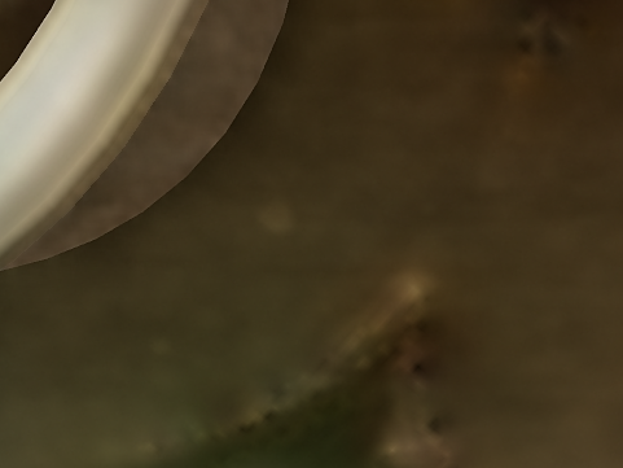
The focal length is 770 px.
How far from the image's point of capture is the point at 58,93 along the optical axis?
0.074m

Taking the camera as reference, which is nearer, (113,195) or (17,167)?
(17,167)

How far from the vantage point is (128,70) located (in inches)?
2.82

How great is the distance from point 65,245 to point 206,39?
4.0 cm

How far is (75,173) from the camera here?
2.91 inches

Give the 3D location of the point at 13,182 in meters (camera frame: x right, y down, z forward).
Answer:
(-0.029, -0.005, 0.075)

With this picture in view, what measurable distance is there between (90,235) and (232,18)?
3.9 centimetres

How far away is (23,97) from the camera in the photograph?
0.075 meters

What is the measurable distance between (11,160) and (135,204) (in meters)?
0.035

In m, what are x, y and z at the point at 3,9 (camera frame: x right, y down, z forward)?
(-0.051, -0.037, 0.129)

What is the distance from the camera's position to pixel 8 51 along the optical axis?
129 mm

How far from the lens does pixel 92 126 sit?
7.3 cm

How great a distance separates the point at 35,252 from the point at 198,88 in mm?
34

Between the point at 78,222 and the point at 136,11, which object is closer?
the point at 136,11

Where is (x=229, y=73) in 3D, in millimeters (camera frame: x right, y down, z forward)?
(-11, -21, 100)

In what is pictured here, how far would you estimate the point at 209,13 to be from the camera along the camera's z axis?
0.088 meters

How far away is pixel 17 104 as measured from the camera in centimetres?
7.5

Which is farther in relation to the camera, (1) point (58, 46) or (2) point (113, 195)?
(2) point (113, 195)

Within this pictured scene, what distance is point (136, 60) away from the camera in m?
0.071

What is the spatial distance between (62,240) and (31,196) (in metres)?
0.034
